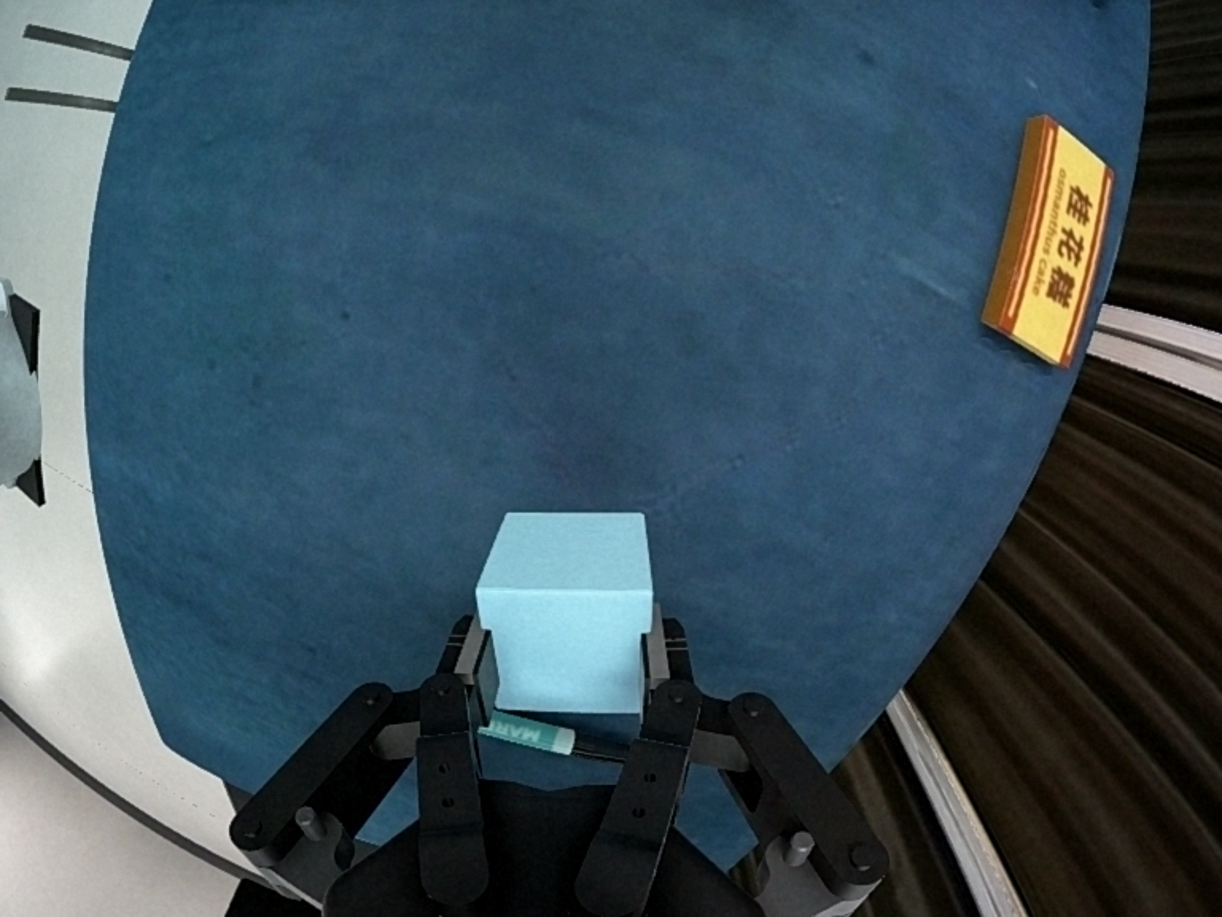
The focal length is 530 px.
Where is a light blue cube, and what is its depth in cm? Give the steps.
Position in the image: (557, 605)
Endpoints: (479, 612), (651, 612)
Size in pixels = 651 - 479 = 172 px
Physical size ≈ 4.9 cm
Distance = focal length * physical size / size in pixels = 530 * 4.9 / 172 = 15.1 cm
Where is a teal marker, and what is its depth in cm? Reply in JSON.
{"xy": [506, 723], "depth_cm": 29.9}
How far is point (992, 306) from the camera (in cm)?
21.1
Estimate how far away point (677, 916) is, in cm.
6.8
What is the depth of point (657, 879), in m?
0.075
